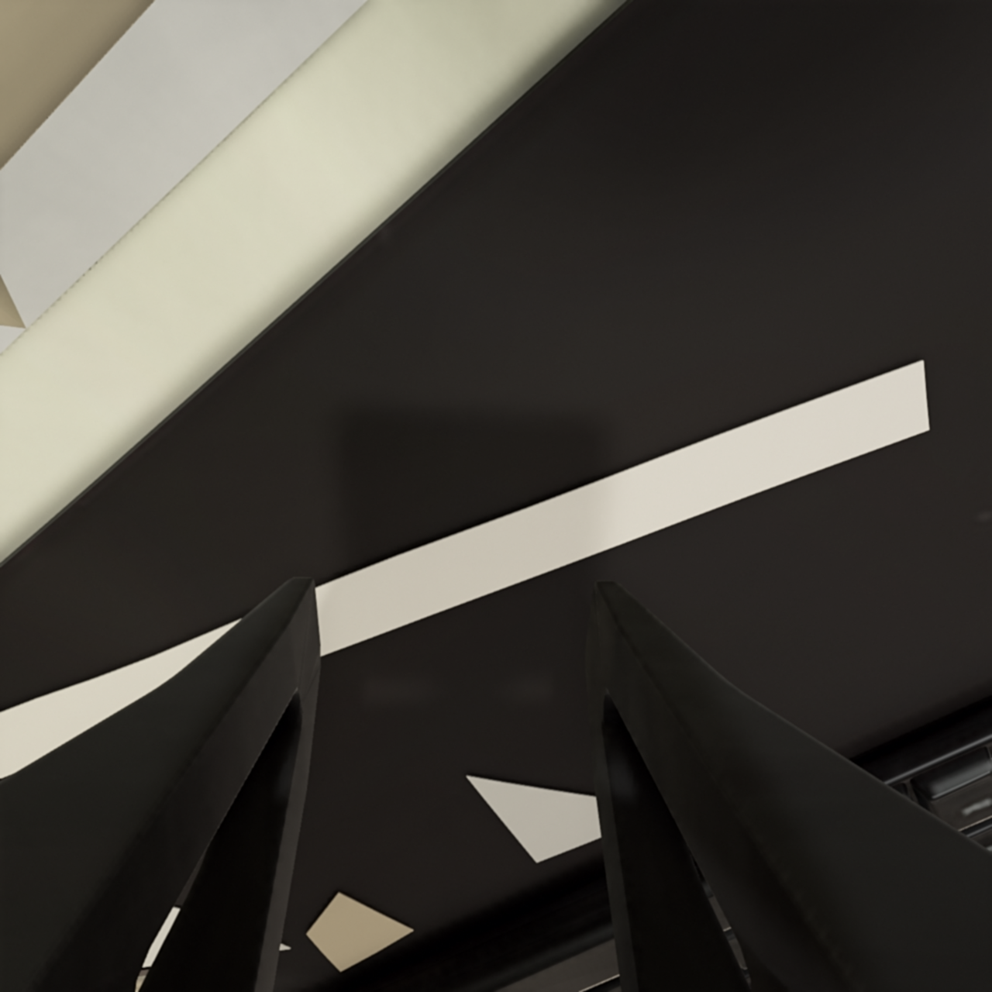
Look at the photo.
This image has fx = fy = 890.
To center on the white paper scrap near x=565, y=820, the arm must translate right.
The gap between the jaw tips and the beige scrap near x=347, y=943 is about 13.4 centimeters.
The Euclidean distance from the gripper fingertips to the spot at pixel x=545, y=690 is 6.5 centimeters.
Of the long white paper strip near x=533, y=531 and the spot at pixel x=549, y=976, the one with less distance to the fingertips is the long white paper strip near x=533, y=531.
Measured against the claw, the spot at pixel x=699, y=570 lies right.
